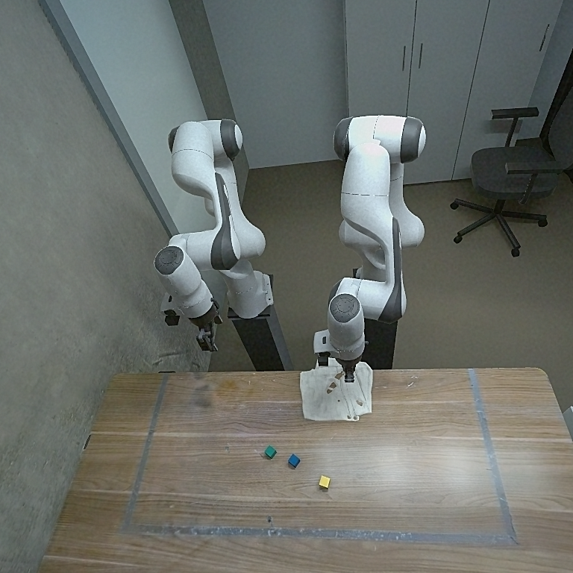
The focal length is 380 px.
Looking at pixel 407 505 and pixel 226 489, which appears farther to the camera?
pixel 226 489

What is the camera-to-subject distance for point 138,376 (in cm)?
139.6

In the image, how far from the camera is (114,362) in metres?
1.442

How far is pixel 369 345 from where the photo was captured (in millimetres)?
1593

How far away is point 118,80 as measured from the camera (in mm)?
1539

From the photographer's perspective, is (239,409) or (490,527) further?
(239,409)

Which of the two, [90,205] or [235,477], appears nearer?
[235,477]

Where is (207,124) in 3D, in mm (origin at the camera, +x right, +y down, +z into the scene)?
(-225, -463, 1079)

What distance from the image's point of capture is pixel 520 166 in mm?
2041

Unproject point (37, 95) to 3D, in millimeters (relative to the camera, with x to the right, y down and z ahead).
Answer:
(-757, -582, 1150)

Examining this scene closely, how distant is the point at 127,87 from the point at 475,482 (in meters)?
1.904

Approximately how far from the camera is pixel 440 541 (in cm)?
95.2

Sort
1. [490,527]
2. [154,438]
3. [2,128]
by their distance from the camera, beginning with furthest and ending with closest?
[154,438] → [2,128] → [490,527]

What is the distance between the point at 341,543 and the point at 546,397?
2.396ft

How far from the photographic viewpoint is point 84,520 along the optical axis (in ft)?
3.660

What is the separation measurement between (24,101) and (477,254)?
2.575 m

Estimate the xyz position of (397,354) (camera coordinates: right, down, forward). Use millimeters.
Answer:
(652, 402, 2224)

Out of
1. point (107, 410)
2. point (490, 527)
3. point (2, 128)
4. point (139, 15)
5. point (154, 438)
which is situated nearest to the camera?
point (490, 527)

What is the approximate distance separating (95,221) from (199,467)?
3.052 feet

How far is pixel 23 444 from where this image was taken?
1.032 m

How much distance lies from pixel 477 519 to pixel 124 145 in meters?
1.744

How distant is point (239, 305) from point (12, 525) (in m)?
0.891

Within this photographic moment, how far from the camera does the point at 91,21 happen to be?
1389mm
